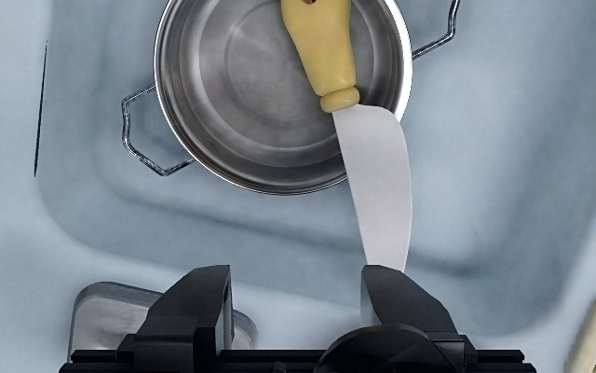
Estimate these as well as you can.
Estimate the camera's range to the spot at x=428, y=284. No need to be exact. Approximately 27 centimeters
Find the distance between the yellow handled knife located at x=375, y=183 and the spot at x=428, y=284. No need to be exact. Approximately 6 centimeters
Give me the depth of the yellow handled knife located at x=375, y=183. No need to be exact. Approximately 24 centimeters
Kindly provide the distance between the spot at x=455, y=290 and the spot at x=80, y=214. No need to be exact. Approximately 17 centimeters
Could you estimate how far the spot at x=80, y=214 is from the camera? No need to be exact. Approximately 25 centimeters
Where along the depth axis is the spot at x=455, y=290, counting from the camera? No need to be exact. Approximately 27 centimeters
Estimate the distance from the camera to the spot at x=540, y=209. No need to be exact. Approximately 26 centimeters
